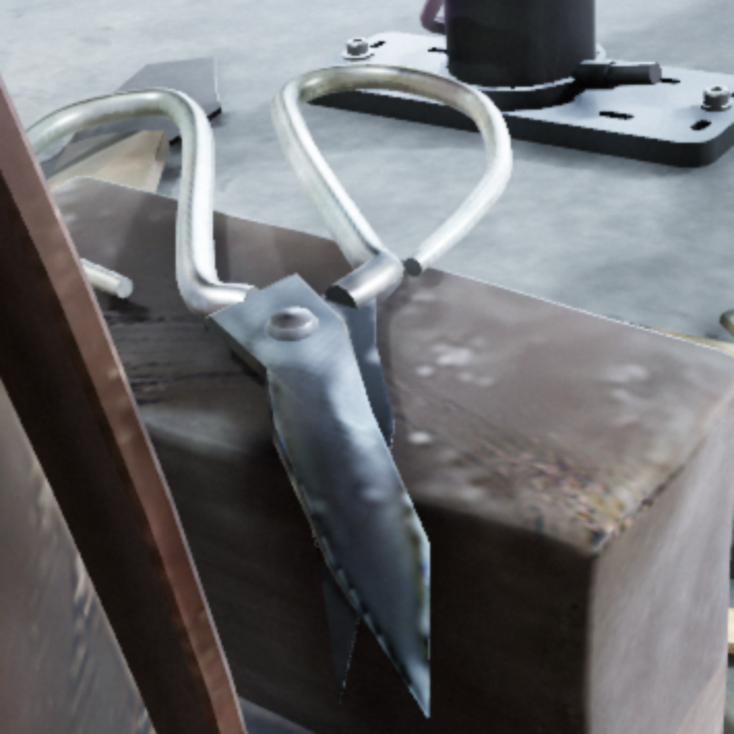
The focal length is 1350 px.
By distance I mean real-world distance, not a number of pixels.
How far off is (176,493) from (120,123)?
1.355 ft

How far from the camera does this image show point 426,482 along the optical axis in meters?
0.200

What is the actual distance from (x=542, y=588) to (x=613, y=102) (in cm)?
39.4

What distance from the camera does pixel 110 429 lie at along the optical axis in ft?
0.443

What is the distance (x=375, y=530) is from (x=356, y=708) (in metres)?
0.064

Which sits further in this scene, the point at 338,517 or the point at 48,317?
the point at 338,517

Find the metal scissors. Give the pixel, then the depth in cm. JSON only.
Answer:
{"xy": [360, 520], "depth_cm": 18.5}

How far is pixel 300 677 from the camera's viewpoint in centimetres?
24.0

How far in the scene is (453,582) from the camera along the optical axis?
201mm

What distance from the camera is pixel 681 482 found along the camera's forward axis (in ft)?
0.657

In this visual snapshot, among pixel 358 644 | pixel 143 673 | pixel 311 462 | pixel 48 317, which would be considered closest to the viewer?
pixel 48 317

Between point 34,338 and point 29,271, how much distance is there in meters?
0.011

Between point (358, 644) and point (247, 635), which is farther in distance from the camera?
point (247, 635)

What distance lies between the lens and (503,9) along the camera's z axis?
0.539 metres

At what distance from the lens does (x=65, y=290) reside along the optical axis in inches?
4.98

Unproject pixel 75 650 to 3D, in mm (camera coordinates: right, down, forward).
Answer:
(-27, 26, 125)

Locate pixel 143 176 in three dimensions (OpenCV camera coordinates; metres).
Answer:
(-0.087, -0.074, 0.535)

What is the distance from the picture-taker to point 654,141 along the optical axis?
1.700ft
